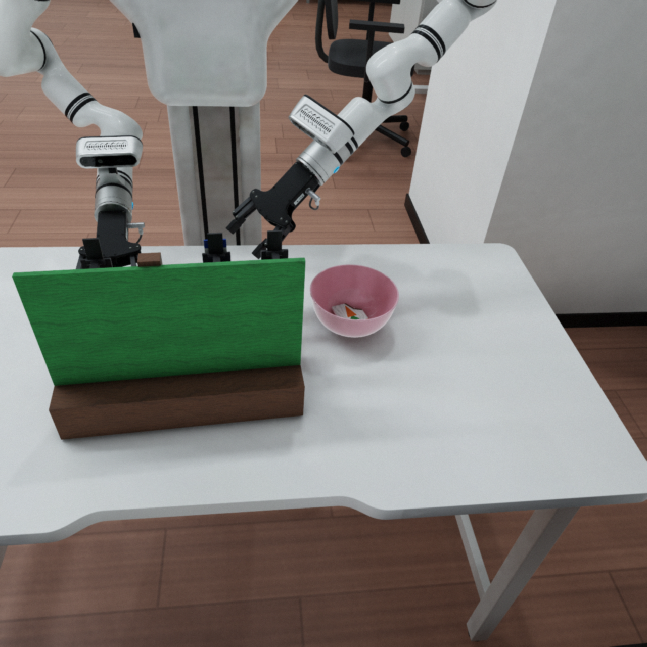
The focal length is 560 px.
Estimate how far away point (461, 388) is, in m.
0.886
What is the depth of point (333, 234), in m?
2.542
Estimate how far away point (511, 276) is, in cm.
112.0
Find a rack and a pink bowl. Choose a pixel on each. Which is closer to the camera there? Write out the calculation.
Rack: at (216, 370), depth: about 79.0 cm
Pink bowl: at (361, 292), depth: about 100.8 cm
Comparison: 79.0 < 100.8
Closer: rack
